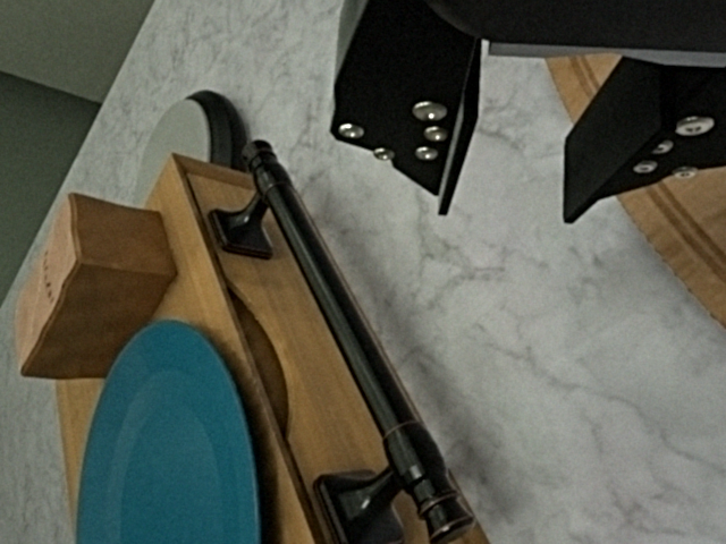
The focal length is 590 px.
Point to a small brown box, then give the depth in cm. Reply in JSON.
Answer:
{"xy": [86, 255], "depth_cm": 39.6}

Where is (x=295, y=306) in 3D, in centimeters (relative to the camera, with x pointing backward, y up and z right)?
(-43.6, -2.6, -5.0)

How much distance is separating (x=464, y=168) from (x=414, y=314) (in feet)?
0.36

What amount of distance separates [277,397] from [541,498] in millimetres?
168

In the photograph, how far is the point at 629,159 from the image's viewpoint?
0.350 ft

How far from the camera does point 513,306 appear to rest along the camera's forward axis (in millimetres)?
372

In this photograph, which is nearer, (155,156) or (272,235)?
(272,235)

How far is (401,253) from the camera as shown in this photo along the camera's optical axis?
452 mm

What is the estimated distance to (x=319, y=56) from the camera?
0.57 meters

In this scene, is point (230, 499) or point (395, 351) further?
point (395, 351)

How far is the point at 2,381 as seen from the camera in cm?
129.8

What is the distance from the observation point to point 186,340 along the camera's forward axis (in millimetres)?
377

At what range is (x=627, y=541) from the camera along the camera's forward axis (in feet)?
0.99

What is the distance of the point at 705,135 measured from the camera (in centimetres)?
10.3

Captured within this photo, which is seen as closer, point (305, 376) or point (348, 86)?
point (348, 86)

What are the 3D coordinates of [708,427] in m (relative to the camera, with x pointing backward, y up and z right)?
(-0.283, -0.075, 0.165)

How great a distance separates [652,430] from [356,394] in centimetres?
18.2

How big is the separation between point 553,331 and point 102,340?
332mm
